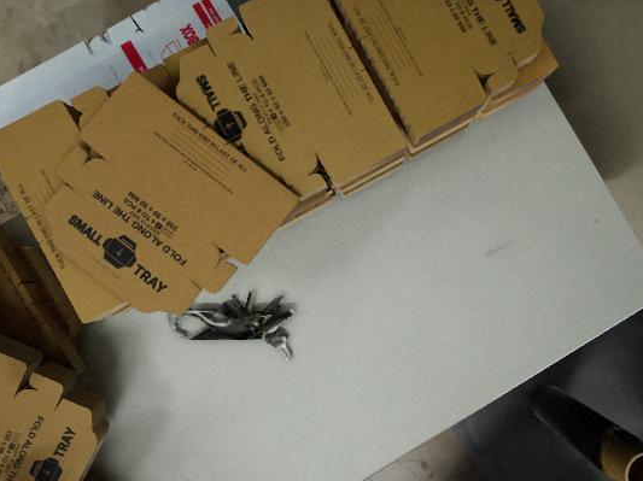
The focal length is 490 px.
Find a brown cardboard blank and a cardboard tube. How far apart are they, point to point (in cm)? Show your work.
Brown cardboard blank: pixel (177, 164), depth ≈ 59.1 cm
Cardboard tube: pixel (617, 443), depth ≈ 102.4 cm
Gap in the image plane ≈ 89.5 cm
Depth gap = 102.4 − 59.1 = 43.3 cm
Total distance = √(gap in the image plane² + depth gap²) = √(89.5² + 43.3²) = 99.4 cm
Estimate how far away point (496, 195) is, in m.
0.766
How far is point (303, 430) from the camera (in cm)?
73.4
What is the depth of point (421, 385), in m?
0.746
